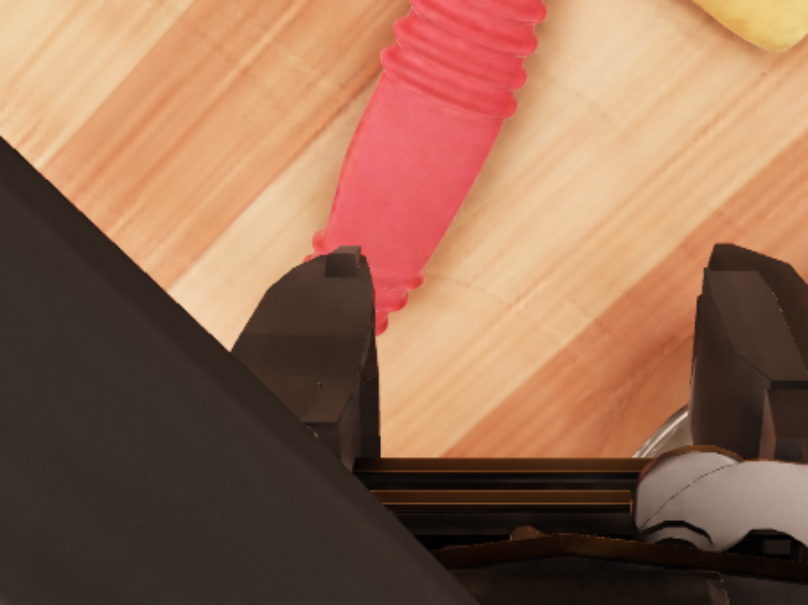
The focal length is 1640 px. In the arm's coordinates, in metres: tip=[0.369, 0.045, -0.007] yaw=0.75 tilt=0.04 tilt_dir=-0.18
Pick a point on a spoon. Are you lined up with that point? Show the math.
Spoon: pixel (422, 176)
Going straight down, the gripper lands at: (502, 126)
Offset right in the picture ~ -0.013 m
Offset up in the picture ~ -0.001 m
Picture right, in the arm's axes = (cos(yaw), sin(yaw)) = (cos(0.75), sin(0.75)) = (0.732, 0.682)
Picture up, in the arm's axes = (-sin(yaw), cos(yaw)) = (-0.682, 0.732)
Move = offset right * picture right + offset up * picture up = -0.013 * (0.732, 0.682) + (-0.001) * (-0.682, 0.732) = (-0.009, -0.010) m
Goal = tip + move = (0.369, 0.045) + (-0.009, -0.010) = (0.360, 0.035) m
Length of the move = sqrt((-0.009)**2 + (-0.010)**2) = 0.013 m
Lined up (within 0.02 m)? 0.013 < 0.02, so yes
